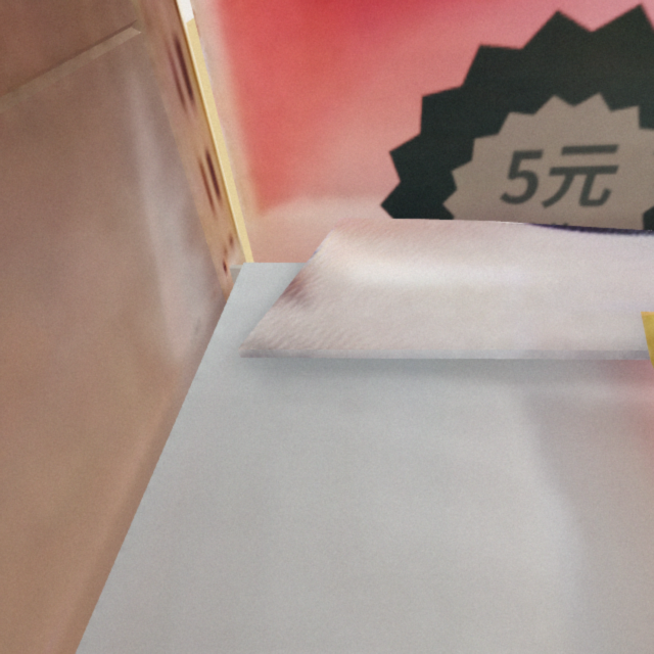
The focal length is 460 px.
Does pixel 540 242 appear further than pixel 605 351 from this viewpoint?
Yes

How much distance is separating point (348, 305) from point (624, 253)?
12.3cm

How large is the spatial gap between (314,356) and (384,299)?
4.1 cm

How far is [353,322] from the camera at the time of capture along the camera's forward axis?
195 millimetres

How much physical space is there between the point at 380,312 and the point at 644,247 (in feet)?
0.399

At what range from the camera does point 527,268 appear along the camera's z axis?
0.671ft

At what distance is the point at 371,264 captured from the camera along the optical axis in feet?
0.727

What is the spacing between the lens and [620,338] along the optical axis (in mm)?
170

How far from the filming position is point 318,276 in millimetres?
220

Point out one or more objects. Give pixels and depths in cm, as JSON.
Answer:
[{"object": "pale flat strip", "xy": [588, 293], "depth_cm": 18.9}]

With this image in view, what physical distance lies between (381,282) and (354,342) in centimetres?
3.9

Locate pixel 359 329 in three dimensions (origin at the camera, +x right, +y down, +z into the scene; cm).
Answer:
(1.3, 0.1, 19.1)

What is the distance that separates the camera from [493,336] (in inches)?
7.03

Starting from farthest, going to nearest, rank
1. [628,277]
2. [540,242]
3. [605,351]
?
[540,242], [628,277], [605,351]

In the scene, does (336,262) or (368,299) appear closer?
(368,299)

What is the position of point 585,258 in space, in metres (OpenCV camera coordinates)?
(0.114, -0.030, 0.205)

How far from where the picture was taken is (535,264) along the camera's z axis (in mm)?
206

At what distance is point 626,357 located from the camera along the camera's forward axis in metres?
0.168
